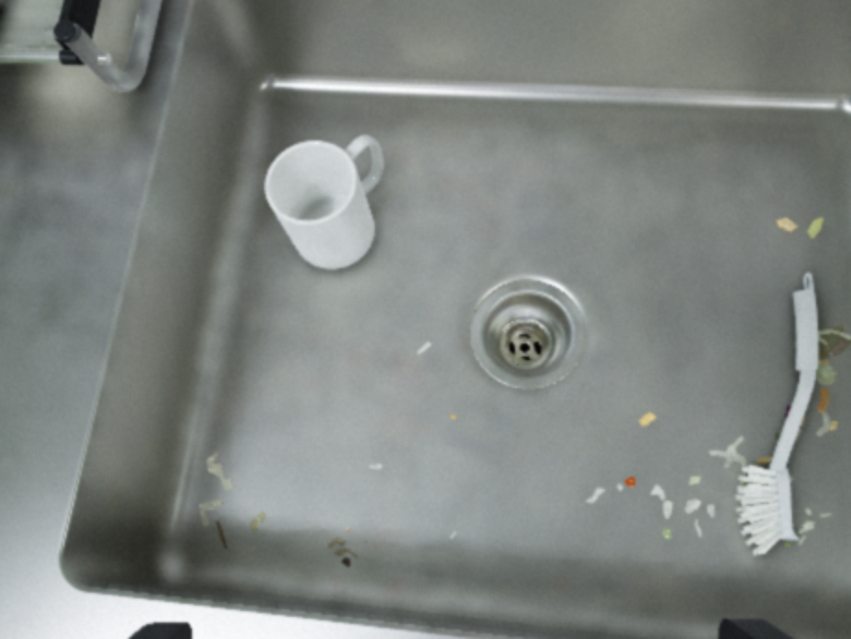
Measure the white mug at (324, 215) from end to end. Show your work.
True size ≈ 12.2 cm
Edges: (324, 142), (324, 267)
Apparent size = 267 - 142 = 125 px
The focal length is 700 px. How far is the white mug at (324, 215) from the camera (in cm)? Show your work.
Depth = focal length * true size / apparent size = 700 * 12.2 / 125 = 68.3 cm
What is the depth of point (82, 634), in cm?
47.2
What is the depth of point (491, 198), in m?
0.726
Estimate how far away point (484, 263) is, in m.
0.710
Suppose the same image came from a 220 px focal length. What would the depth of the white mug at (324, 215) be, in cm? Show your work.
Depth = focal length * true size / apparent size = 220 * 12.2 / 125 = 21.5 cm
